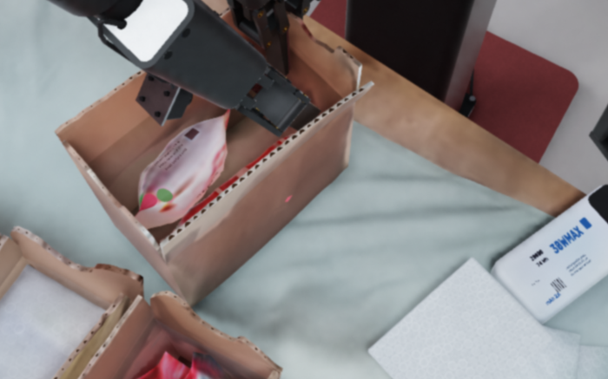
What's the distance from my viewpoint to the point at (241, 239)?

I'd estimate 28.5 in.

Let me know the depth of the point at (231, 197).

It's roughly 24.2 in from the lens.

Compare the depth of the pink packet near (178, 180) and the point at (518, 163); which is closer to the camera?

Should be the pink packet near (178, 180).

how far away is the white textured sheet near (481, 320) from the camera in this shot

The white textured sheet near (481, 320) sits about 28.5 in away.

